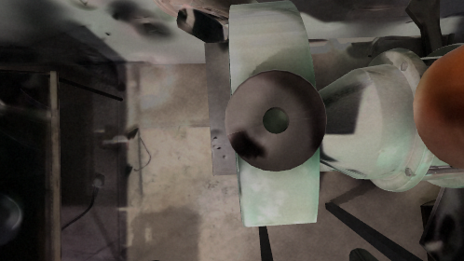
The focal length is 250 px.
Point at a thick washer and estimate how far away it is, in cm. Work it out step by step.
Position in the image: (283, 93)
Opposite edges: (235, 152), (315, 88)
Apparent span = √((315 − 235)² + (152 − 88)²) = 102 px
True span ≈ 5.3 cm
Depth = focal length × true span ÷ apparent span = 250 × 5.3 ÷ 102 = 13.0 cm
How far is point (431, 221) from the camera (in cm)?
38.2
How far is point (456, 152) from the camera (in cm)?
16.0
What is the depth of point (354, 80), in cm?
22.1
